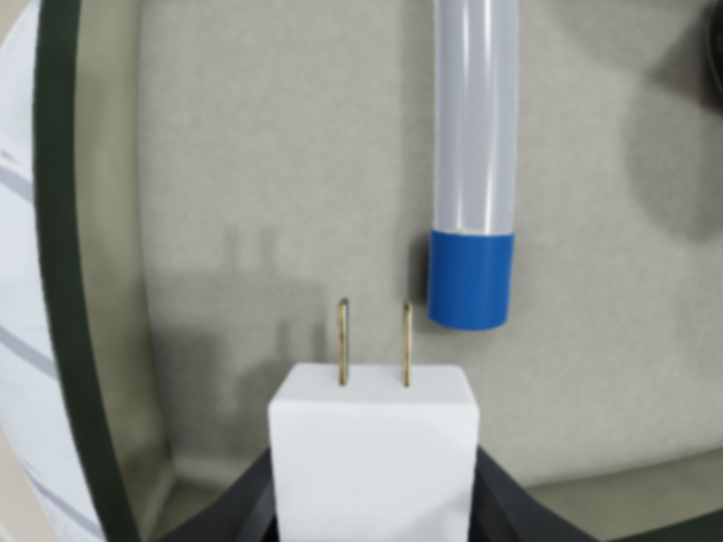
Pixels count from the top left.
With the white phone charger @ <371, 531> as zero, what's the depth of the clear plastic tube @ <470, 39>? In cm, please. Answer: 3
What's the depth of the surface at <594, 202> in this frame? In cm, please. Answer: 15
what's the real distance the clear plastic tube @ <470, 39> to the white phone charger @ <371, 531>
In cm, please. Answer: 12
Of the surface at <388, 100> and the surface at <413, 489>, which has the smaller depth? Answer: surface at <413, 489>
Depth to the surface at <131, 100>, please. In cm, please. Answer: 14
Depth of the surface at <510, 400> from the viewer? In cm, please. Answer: 17
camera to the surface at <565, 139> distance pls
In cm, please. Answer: 15
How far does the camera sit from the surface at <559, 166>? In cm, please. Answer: 15
